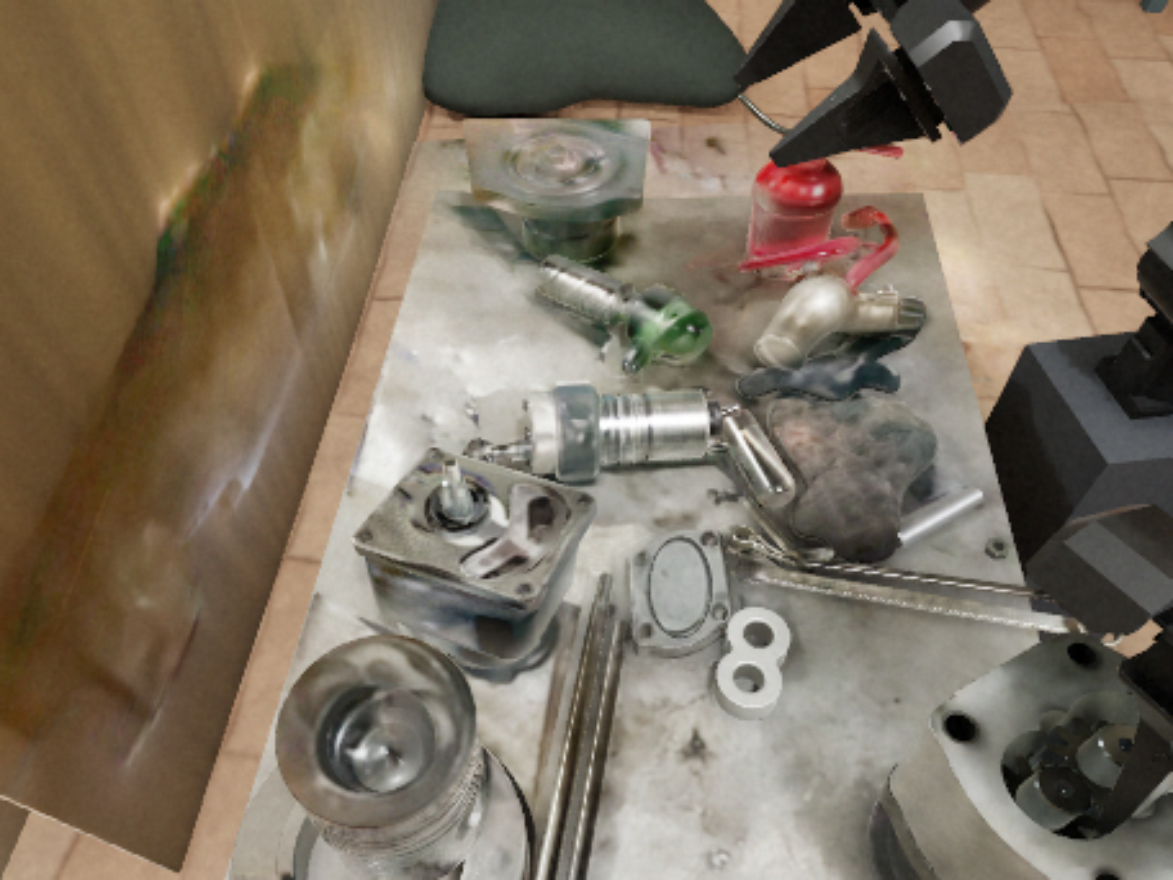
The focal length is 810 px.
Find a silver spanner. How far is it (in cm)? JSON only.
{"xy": [760, 569], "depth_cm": 59.5}
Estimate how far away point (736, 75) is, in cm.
49.1
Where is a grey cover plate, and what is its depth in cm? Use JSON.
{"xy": [662, 616], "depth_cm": 56.6}
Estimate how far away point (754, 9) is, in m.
1.729
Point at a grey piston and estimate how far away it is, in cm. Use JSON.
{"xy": [389, 811], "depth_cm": 36.4}
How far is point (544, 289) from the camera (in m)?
0.790
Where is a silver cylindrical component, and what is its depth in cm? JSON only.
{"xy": [567, 420], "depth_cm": 62.5}
